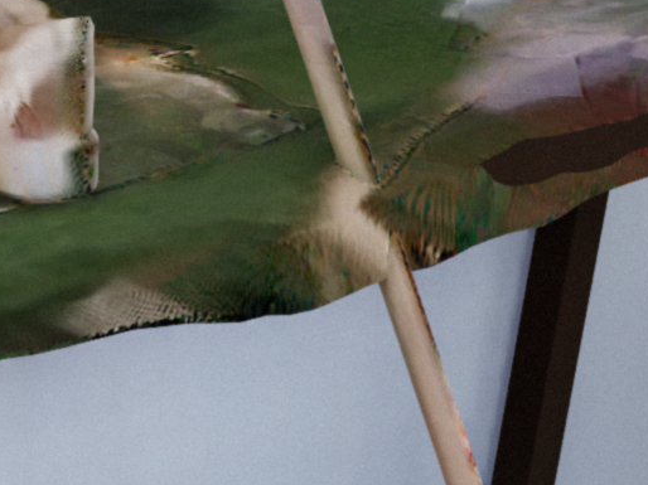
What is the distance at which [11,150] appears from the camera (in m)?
1.669

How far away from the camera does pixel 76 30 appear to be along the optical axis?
1.655m

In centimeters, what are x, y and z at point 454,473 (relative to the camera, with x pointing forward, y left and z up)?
(181.7, -8.0, -14.2)

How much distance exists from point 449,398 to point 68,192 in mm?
288

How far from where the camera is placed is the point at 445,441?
1815mm

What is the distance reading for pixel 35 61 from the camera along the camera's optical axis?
5.423 feet

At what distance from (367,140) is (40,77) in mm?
247

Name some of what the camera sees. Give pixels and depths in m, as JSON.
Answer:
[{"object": "wooden stick", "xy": [309, 38], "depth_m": 1.798}]

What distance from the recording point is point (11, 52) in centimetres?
166.0

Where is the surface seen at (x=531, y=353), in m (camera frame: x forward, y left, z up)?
(2.542, -0.179, -0.096)

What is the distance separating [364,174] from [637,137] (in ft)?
0.858

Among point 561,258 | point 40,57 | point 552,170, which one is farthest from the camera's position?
point 561,258

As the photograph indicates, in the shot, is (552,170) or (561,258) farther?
(561,258)

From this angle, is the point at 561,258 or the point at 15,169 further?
the point at 561,258

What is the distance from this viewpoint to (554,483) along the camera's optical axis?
8.549ft

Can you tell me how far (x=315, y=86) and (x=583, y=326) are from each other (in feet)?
2.604

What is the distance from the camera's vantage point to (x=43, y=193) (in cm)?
168.3

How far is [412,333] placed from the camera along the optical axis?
1811 millimetres
